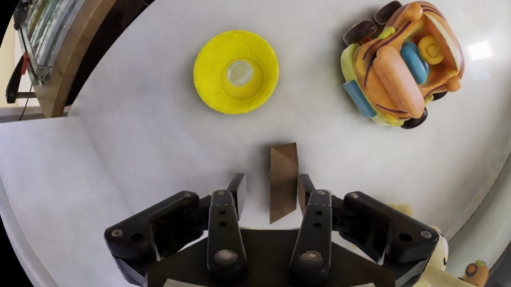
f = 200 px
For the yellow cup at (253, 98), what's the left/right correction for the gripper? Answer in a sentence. Measured sideways from the fingers, the position of the yellow cup at (253, 98) is 15mm to the left.
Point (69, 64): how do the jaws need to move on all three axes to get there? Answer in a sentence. Seen from the gripper's frame, the fingertips reach point (69, 64) by moving 328mm to the left, 145mm up and 47mm forward.
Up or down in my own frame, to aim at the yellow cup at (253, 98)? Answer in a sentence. To point straight at the yellow cup at (253, 98), the robot's hand shifts in its camera picture up.
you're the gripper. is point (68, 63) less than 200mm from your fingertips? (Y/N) N
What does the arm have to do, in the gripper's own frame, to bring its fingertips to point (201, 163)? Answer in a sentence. Using the gripper's own axes, the move from the fingertips to point (201, 163) is 62mm to the left, 12mm up and 15mm forward.
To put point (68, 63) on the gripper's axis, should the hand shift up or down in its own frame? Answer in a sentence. In the gripper's own frame, pointing straight at point (68, 63) requires the gripper to move up.
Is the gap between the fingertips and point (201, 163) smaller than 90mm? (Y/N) Y
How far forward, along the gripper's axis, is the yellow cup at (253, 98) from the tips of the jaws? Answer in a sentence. Looking down the gripper's axis, the fingertips are behind the yellow cup at (253, 98) by 13mm.
